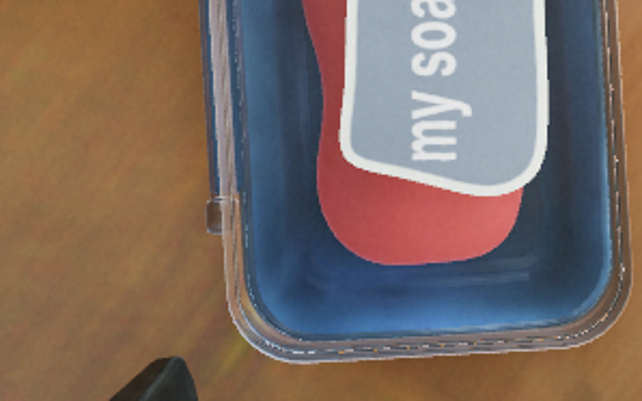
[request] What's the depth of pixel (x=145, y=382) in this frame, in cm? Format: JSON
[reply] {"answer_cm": 9.6}
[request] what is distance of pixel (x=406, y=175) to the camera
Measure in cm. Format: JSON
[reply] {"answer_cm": 9.4}
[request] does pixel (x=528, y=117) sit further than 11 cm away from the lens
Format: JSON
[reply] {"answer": false}
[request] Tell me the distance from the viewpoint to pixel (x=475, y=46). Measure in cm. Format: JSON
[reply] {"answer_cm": 8.7}
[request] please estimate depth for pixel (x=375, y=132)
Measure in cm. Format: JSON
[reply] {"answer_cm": 9.4}
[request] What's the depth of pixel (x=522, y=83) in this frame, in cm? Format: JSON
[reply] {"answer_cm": 8.6}
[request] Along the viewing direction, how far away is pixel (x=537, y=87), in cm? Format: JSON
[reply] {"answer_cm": 8.6}
